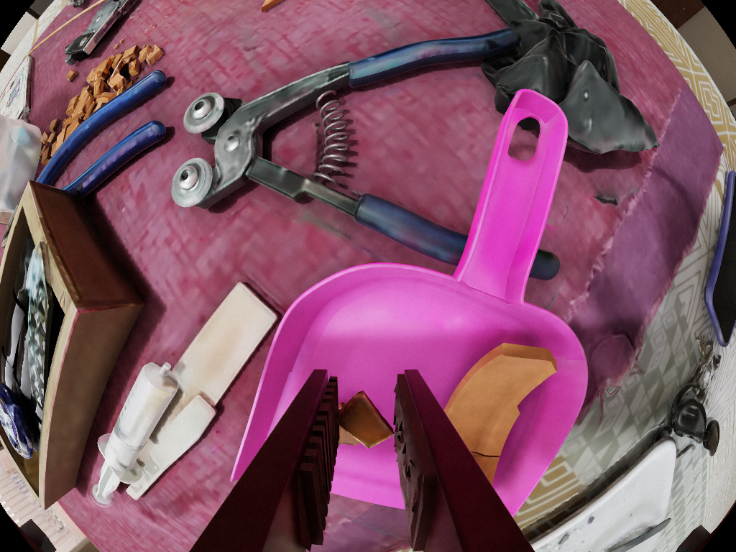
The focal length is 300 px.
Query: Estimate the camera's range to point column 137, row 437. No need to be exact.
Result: Approx. 10 centimeters.
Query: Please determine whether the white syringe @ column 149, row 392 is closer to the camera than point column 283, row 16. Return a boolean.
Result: True
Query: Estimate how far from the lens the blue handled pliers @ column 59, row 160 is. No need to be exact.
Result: Approx. 11 centimeters.
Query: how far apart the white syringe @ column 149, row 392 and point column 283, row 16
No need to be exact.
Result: Approx. 21 centimeters.
